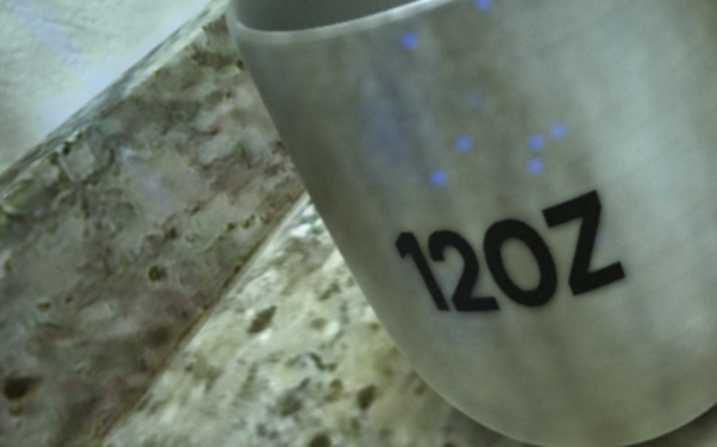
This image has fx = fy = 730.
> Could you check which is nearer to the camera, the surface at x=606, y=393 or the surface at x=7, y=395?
surface at x=606, y=393
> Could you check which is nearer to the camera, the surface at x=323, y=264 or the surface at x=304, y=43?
surface at x=304, y=43
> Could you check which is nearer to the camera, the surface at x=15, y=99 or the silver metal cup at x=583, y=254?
silver metal cup at x=583, y=254
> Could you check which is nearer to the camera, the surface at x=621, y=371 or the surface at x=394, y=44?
surface at x=394, y=44
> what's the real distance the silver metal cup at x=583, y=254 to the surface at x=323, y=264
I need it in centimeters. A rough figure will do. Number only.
15
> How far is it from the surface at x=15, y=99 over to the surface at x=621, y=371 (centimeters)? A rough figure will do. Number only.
18
